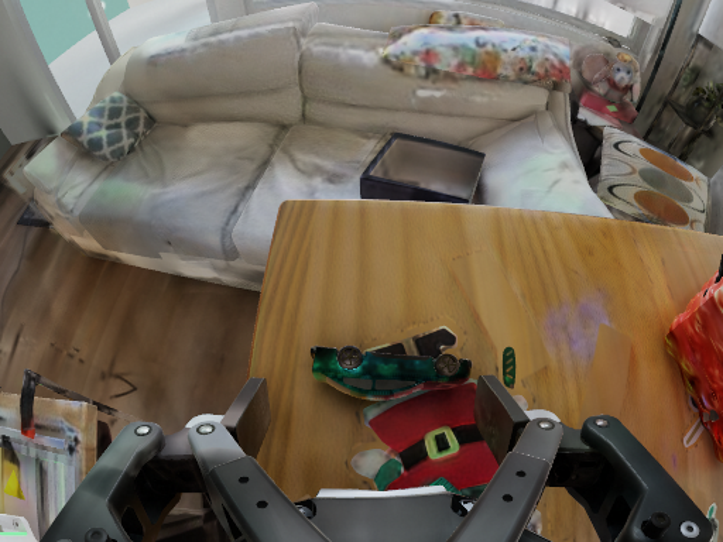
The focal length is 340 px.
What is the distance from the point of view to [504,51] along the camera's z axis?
0.888 m

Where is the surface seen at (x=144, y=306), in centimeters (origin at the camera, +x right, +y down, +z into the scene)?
(-88.3, 14.7, 119.2)

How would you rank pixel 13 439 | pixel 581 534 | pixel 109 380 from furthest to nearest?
pixel 109 380 → pixel 13 439 → pixel 581 534

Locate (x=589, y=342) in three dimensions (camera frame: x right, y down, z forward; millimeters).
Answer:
(132, 41, 164)

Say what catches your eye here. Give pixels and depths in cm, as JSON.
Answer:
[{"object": "lattice patterned cushion", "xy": [117, 136], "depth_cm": 107.7}, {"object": "toy car", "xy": [329, 362], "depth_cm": 13.6}, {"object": "flowered pillow", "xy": [408, 45], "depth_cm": 96.8}]

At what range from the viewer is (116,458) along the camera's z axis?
2.48 inches

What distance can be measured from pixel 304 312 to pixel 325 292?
0.63 inches

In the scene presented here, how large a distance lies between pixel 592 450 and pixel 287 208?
20.4 centimetres

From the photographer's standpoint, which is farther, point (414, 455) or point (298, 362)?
point (298, 362)

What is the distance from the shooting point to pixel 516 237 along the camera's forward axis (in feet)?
0.663

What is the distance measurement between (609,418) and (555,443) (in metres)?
0.025

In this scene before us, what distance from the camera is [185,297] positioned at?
1.218m

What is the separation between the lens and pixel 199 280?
1.257 meters

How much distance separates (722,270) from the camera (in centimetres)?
11.7

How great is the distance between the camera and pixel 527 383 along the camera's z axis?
0.155 m

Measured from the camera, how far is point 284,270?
0.190m

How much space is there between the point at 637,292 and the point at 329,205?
220mm

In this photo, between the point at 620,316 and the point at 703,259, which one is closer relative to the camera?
the point at 620,316
